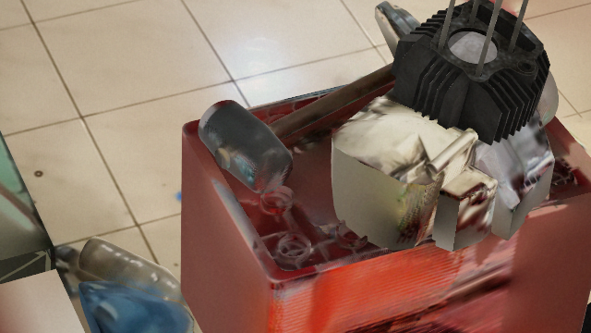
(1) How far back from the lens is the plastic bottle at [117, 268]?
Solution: It's 2.70 metres away.
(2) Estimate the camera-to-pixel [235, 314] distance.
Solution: Close to 1.83 metres.
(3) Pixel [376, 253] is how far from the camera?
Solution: Close to 1.72 metres.
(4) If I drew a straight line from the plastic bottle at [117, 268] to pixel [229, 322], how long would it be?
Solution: My estimate is 0.87 metres.
